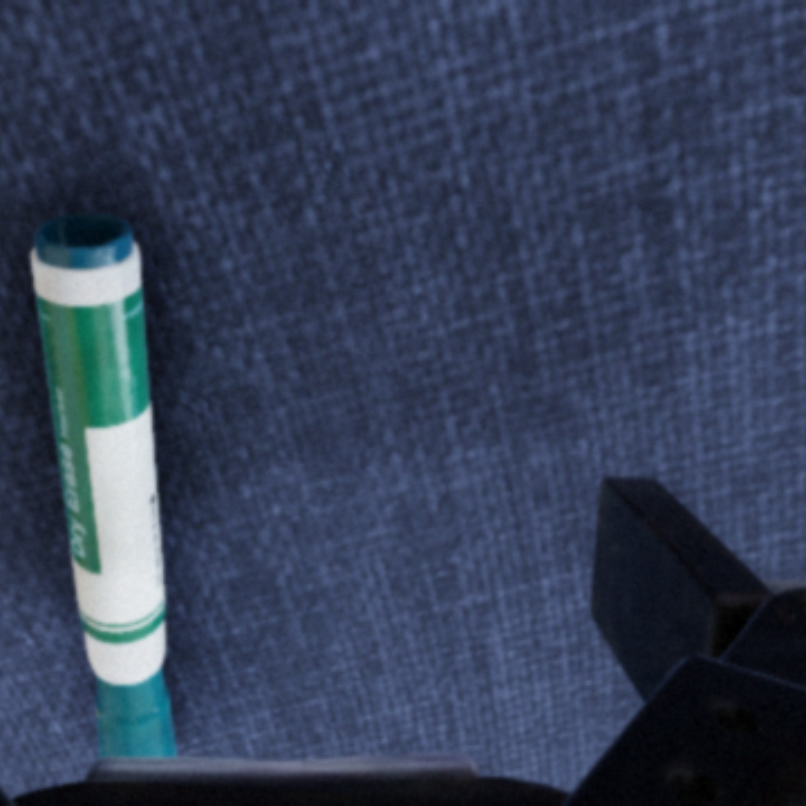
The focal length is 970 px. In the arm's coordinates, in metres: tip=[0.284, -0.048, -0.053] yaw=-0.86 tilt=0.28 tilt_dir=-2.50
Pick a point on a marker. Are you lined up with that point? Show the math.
Marker: at (104, 283)
Spot straight below the gripper: (291, 380)
Offset right in the picture: about -0.030 m
Offset up in the picture: about 0.027 m
Picture right, in the arm's axes = (cos(yaw), sin(yaw)) = (cos(-0.86), sin(-0.86)) = (0.652, -0.758)
Picture up, in the arm's axes = (-sin(yaw), cos(yaw)) = (0.758, 0.652)
Move = offset right * picture right + offset up * picture up = -0.030 * (0.652, -0.758) + 0.027 * (0.758, 0.652) = (0.001, 0.040) m
New position = tip + move = (0.284, -0.048) + (0.001, 0.040) = (0.285, -0.008) m
Length of the move = sqrt(0.001^2 + 0.040^2) = 0.040 m
Lined up (within 0.02 m)? 0.040 >= 0.02, so no
